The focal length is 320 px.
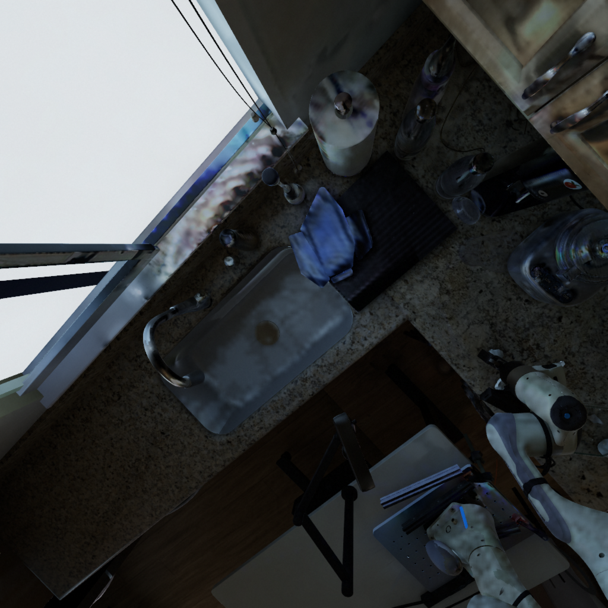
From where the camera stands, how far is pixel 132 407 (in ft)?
4.160

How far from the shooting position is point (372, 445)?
2118 mm

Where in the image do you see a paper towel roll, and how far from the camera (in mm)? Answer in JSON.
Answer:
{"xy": [350, 129], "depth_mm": 689}

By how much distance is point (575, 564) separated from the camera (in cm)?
187.5

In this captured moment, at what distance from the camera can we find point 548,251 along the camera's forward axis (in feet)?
2.721

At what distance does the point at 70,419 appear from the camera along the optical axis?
1.326 meters

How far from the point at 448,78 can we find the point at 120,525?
6.396 feet

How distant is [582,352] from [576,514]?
0.580 meters

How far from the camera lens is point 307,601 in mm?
1294

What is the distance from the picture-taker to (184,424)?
4.079ft

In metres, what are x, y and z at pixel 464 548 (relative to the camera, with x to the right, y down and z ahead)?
(0.491, 0.749, 0.971)

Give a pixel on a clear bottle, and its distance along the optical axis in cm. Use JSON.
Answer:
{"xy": [453, 180], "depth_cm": 77.9}

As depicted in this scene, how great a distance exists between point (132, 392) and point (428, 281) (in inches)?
46.57

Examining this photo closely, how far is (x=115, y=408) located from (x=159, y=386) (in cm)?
23.0

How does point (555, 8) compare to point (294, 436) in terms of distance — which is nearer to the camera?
point (555, 8)

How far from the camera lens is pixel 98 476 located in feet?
4.449

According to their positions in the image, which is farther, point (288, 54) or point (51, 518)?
point (51, 518)

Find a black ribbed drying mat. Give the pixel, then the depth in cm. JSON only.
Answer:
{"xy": [394, 253], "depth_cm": 99.5}

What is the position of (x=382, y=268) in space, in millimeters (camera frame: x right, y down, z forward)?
(250, -114, 1011)

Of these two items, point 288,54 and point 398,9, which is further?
point 398,9
